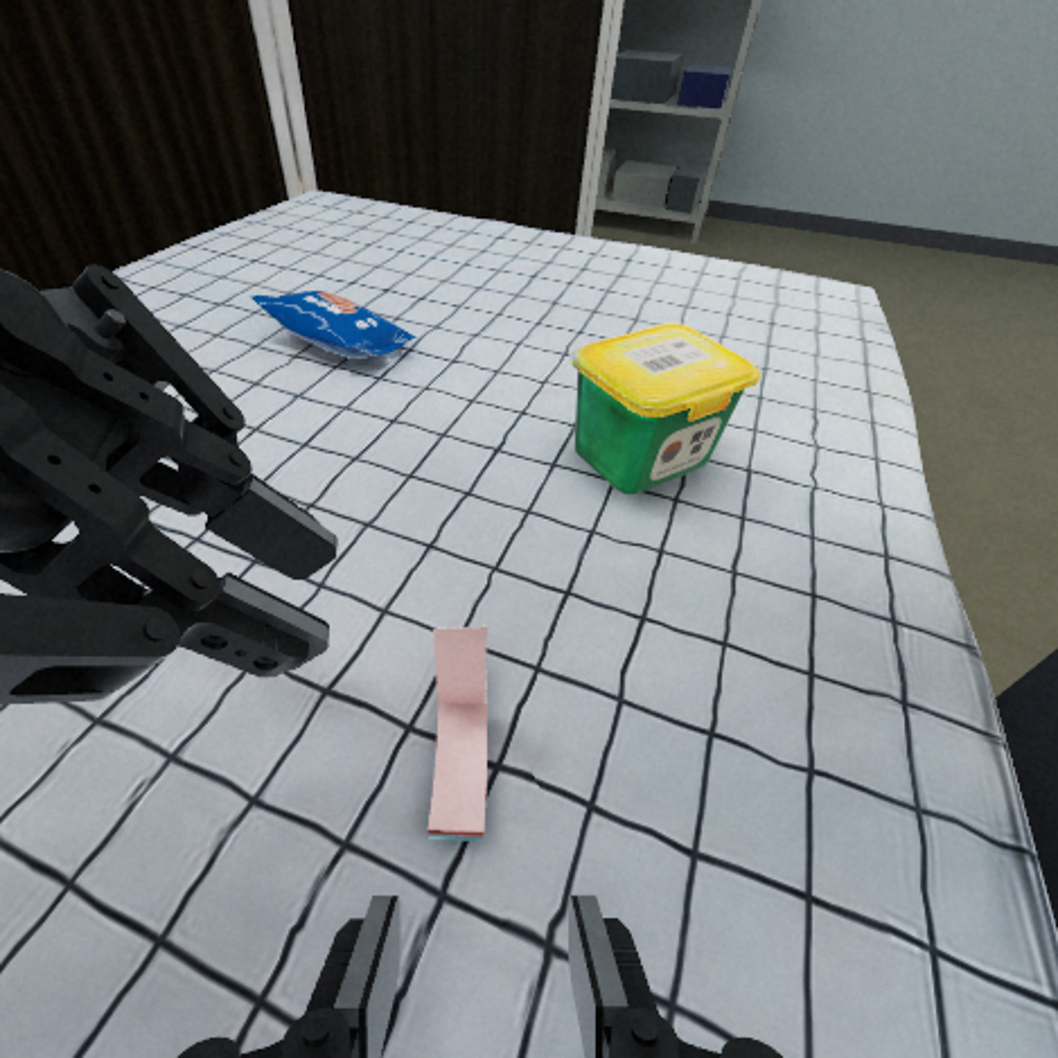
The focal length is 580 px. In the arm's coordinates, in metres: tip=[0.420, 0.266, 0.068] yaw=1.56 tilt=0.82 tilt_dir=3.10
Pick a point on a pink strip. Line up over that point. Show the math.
Pink strip: pixel (452, 770)
Where the gripper would land: (481, 971)
Error right in the image ≈ -0.012 m
Error up in the image ≈ 0.059 m
Image right, in the arm's axes = (cos(yaw), sin(yaw)) = (cos(1.56), sin(1.56)) = (0.011, 1.000)
Image up, in the arm's axes = (-sin(yaw), cos(yaw)) = (-1.000, 0.011)
Move = error right × image right + error up × image up = -0.012 × (0.011, 1.000) + 0.059 × (-1.000, 0.011) = (-0.059, -0.011) m
New position = tip + move = (0.420, 0.266) + (-0.059, -0.011) = (0.361, 0.255) m
Distance to move = √((-0.059)² + (-0.011)²) = 0.060 m
Already lined up (within 0.02 m)? 0.060 ≥ 0.02, so no
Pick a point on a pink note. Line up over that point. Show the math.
Pink note: pixel (456, 671)
Where the gripper would land: (481, 971)
Error right in the image ≈ -0.011 m
Error up in the image ≈ 0.089 m
Image right, in the arm's axes = (cos(yaw), sin(yaw)) = (cos(1.56), sin(1.56)) = (0.011, 1.000)
Image up, in the arm's axes = (-sin(yaw), cos(yaw)) = (-1.000, 0.011)
Move = error right × image right + error up × image up = -0.011 × (0.011, 1.000) + 0.089 × (-1.000, 0.011) = (-0.089, -0.010) m
New position = tip + move = (0.420, 0.266) + (-0.089, -0.010) = (0.331, 0.256) m
Distance to move = √((-0.089)² + (-0.010)²) = 0.090 m
Already lined up (within 0.02 m)? 0.090 ≥ 0.02, so no
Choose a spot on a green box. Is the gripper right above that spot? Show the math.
Green box: pixel (605, 425)
Where the gripper would land: (481, 971)
Error right in the image ≈ 0.066 m
Error up in the image ≈ 0.242 m
Image right, in the arm's axes = (cos(yaw), sin(yaw)) = (cos(1.56), sin(1.56)) = (0.011, 1.000)
Image up, in the arm's axes = (-sin(yaw), cos(yaw)) = (-1.000, 0.011)
Move = error right × image right + error up × image up = 0.066 × (0.011, 1.000) + 0.242 × (-1.000, 0.011) = (-0.241, 0.069) m
New position = tip + move = (0.420, 0.266) + (-0.241, 0.069) = (0.179, 0.335) m
Distance to move = √((-0.241)² + 0.069²) = 0.251 m
Lined up (within 0.02 m)? 0.251 ≥ 0.02, so no
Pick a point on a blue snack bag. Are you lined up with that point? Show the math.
Blue snack bag: pixel (301, 314)
Where the gripper would land: (481, 971)
Error right in the image ≈ -0.141 m
Error up in the image ≈ 0.390 m
Image right, in the arm's axes = (cos(yaw), sin(yaw)) = (cos(1.56), sin(1.56)) = (0.011, 1.000)
Image up, in the arm's axes = (-sin(yaw), cos(yaw)) = (-1.000, 0.011)
Move = error right × image right + error up × image up = -0.141 × (0.011, 1.000) + 0.390 × (-1.000, 0.011) = (-0.392, -0.137) m
New position = tip + move = (0.420, 0.266) + (-0.392, -0.137) = (0.028, 0.129) m
Distance to move = √((-0.392)² + (-0.137)²) = 0.415 m
Lined up (within 0.02 m)? 0.415 ≥ 0.02, so no
